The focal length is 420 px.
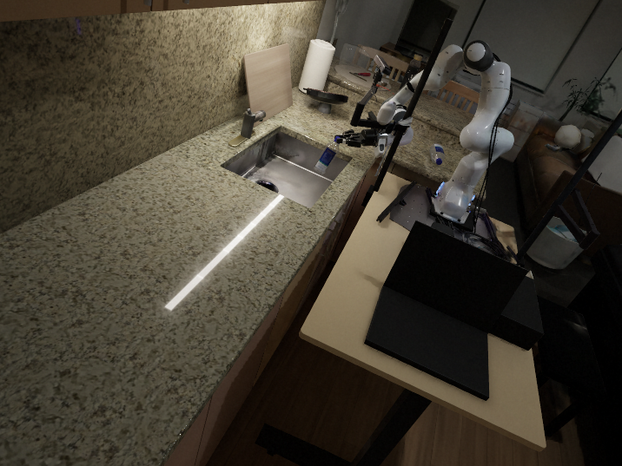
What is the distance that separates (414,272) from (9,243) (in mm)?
1072

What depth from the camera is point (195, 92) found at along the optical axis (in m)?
1.561

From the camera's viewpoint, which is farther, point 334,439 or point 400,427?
point 334,439

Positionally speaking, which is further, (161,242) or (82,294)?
(161,242)

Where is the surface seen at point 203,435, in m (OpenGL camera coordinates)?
(-0.297, -0.565, -1.177)

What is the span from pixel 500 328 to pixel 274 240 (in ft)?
2.506

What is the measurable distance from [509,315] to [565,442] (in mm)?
1328

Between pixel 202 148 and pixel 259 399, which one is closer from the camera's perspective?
pixel 202 148

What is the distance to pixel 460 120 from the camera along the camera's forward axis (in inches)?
101.81

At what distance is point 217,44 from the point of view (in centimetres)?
156.0

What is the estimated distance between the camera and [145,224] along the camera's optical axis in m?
1.218

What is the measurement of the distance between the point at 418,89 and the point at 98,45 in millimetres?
1085

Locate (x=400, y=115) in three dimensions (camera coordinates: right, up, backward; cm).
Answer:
(39.2, 50.6, -182.1)

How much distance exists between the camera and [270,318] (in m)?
1.378

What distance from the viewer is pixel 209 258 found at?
3.873 ft

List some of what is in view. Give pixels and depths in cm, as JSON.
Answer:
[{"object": "cutting board", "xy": [270, 63], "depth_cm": 198.2}, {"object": "laptop computer", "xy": [436, 311], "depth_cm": 130.3}, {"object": "paper towel roll", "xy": [318, 55], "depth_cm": 233.7}]

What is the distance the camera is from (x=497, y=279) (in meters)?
1.234

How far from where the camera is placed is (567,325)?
6.922 ft
